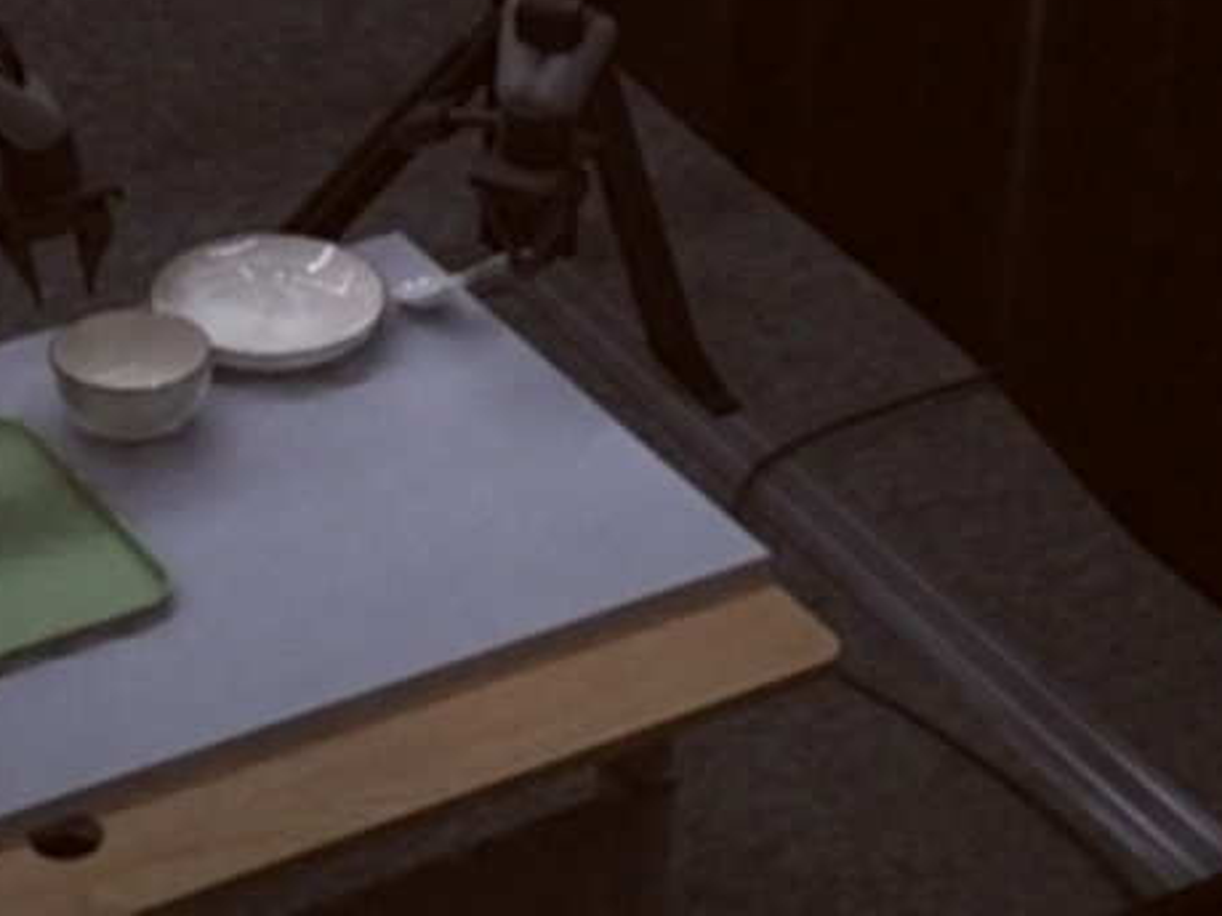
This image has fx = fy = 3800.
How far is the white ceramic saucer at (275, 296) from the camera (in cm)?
285.0
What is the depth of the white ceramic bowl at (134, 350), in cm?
269.0
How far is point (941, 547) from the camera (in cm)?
372.4
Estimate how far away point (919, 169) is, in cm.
404.6
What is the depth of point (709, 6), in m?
4.359
